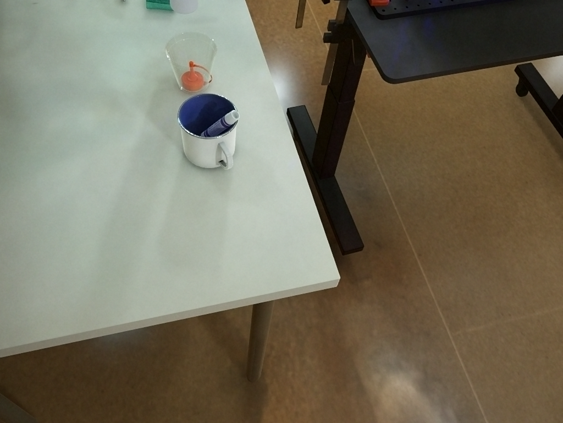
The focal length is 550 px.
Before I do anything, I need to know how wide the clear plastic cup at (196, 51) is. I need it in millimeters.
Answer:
86 millimeters.
